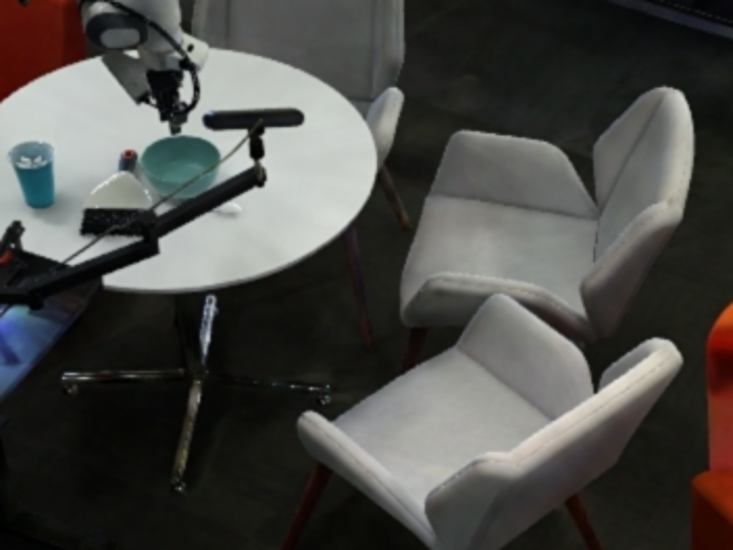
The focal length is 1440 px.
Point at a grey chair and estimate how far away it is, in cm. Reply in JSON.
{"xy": [502, 432], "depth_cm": 311.3}
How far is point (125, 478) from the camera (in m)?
3.566
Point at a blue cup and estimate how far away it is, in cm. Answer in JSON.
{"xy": [32, 184], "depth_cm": 301.4}
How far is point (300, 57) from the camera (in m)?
3.880
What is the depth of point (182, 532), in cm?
346.2
